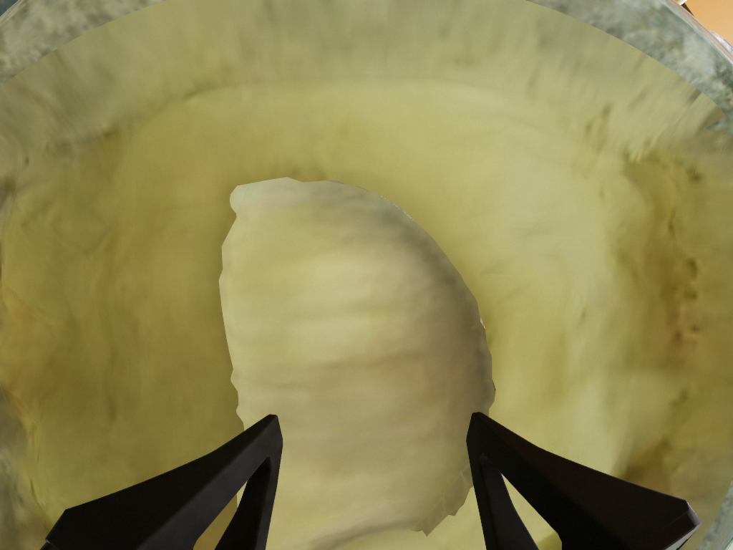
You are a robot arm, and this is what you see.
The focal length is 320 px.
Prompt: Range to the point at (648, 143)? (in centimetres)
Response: It's about 12.4 centimetres away.

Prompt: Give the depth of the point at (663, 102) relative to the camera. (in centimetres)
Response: I'd estimate 9.0 centimetres.

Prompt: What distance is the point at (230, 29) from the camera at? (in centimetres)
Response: 7.6 centimetres or so.

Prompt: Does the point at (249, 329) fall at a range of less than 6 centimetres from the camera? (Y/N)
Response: N.

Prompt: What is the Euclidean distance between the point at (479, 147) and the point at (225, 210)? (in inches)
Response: About 4.3 inches.

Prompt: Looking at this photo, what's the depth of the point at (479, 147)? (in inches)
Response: Around 4.4 inches.

